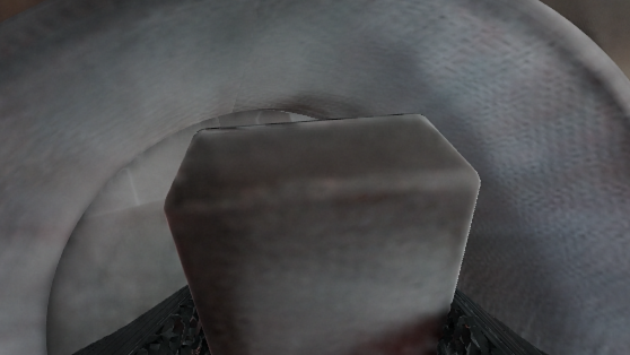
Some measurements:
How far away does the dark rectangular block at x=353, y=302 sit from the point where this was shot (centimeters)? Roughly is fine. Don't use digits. seven centimetres
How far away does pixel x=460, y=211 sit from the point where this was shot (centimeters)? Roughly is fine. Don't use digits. six centimetres
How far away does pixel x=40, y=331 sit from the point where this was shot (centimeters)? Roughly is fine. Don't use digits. nineteen centimetres
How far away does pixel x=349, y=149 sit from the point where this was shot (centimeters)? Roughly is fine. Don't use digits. seven centimetres
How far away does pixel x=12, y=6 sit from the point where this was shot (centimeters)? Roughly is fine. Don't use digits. thirty-six centimetres
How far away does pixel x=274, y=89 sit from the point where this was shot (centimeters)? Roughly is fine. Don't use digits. twenty-two centimetres
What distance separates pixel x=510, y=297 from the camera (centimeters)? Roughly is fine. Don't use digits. twenty-three centimetres
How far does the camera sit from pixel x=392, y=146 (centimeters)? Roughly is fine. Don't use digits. seven centimetres
